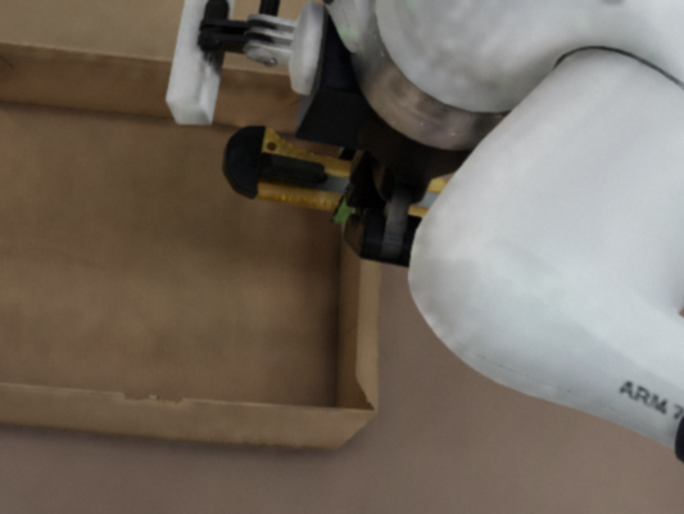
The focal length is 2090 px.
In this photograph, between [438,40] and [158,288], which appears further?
[158,288]

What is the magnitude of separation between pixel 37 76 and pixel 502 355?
1.528ft

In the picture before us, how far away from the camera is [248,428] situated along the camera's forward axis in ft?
3.64

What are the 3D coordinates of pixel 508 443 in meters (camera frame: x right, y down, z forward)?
(0.095, 0.107, 1.192)

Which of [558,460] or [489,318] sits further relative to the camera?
[558,460]

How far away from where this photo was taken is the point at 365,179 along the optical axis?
989mm

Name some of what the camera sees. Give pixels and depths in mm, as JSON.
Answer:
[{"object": "yellow box cutter", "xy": [309, 184], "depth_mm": 1046}]

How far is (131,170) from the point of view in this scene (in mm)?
1174

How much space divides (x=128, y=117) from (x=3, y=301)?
0.427ft

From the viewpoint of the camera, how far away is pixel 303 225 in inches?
46.94

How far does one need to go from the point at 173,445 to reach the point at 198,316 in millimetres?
73

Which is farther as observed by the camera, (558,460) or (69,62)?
(558,460)

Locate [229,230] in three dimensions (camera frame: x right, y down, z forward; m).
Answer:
(-0.064, -0.015, 1.180)

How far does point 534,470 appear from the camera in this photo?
46.93 inches

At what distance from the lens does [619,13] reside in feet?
2.43

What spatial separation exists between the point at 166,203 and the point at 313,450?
16.1 centimetres

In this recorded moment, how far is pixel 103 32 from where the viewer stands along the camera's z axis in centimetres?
110.2

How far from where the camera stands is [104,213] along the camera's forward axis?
1.16m
